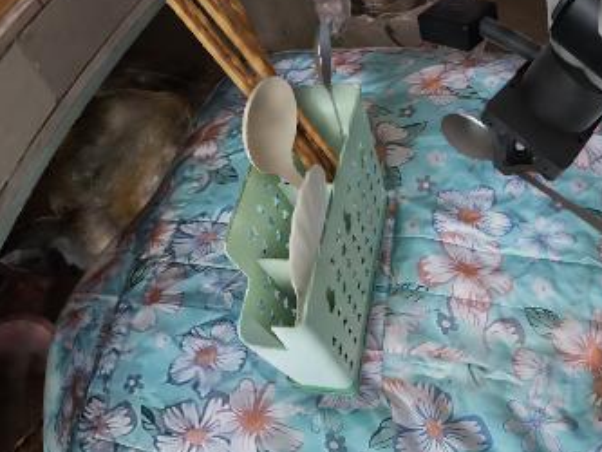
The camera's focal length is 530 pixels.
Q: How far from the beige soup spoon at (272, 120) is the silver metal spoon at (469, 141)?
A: Best guess: 16.9 centimetres.
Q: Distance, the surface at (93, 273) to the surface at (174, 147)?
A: Best guess: 19.2 centimetres.
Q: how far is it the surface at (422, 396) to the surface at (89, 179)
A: The distance is about 45.5 centimetres.
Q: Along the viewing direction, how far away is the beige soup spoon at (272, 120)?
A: Looks like 37.2 centimetres.
